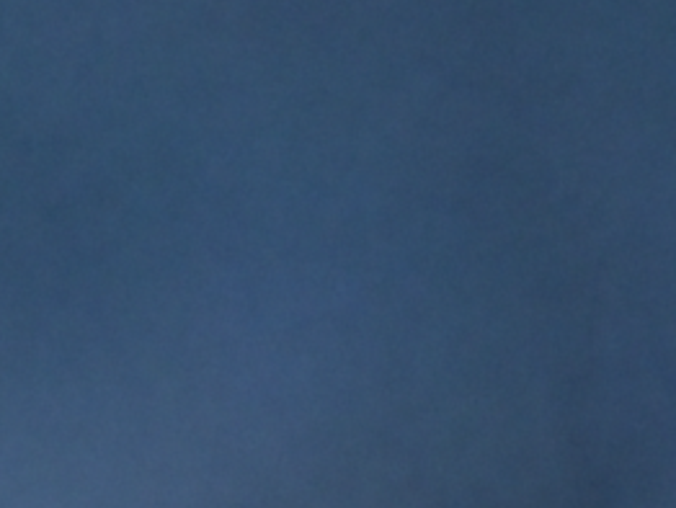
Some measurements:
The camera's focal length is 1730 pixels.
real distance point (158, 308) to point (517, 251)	2.8 cm.
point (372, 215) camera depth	13.3 cm.
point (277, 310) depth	13.6 cm.
